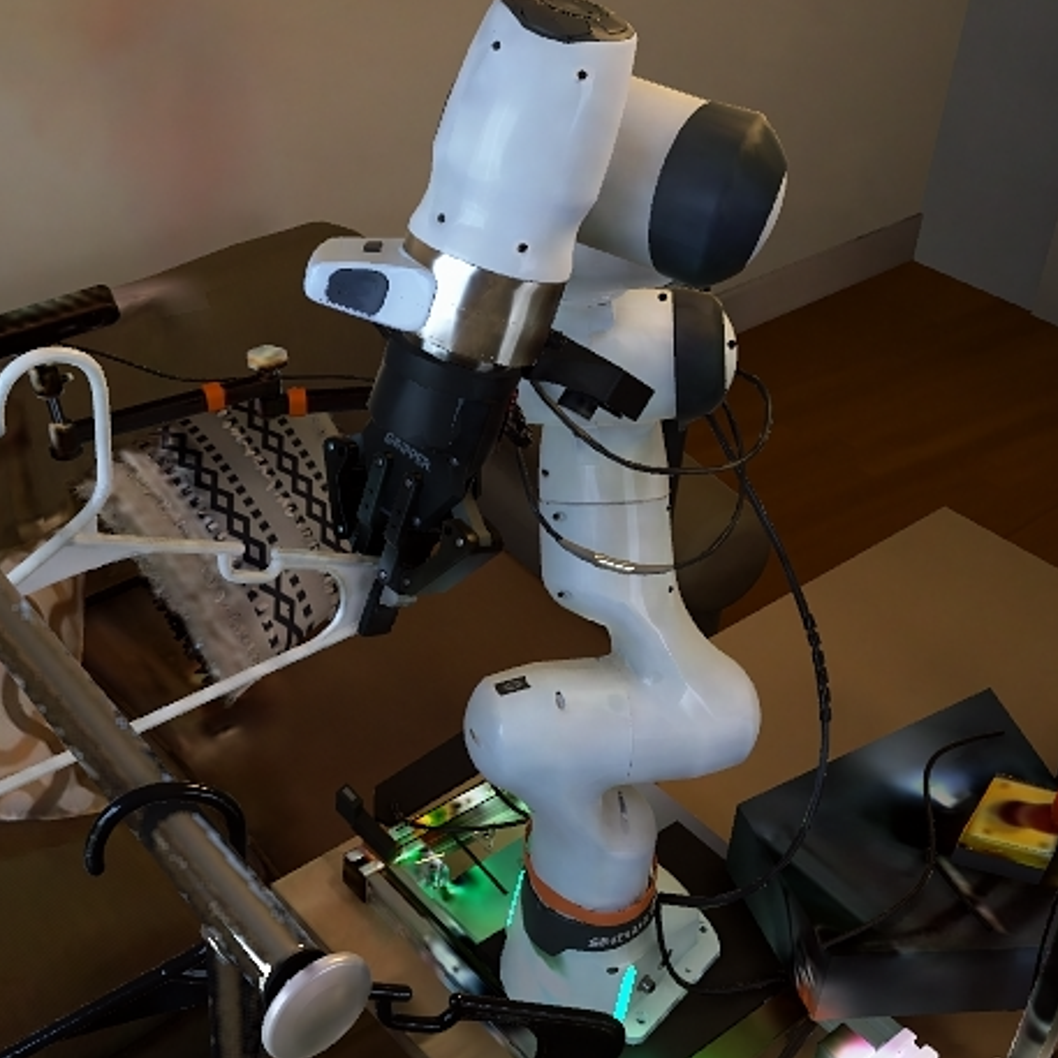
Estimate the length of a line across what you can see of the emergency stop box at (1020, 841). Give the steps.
Physical size ≈ 10.0 cm
Edges: (1011, 879), (1036, 784)
Apparent size = √((1036 − 1011)² + (879 − 784)²) = 98 px
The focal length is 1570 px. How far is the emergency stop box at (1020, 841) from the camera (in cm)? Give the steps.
Distance = focal length × physical size / apparent size = 1570 × 10.0 / 98 = 160.2 cm
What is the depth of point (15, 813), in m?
2.013
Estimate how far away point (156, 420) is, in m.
1.572
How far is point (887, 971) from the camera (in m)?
1.446
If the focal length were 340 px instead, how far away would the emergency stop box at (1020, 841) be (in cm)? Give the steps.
Distance = focal length × physical size / apparent size = 340 × 10.0 / 98 = 34.7 cm
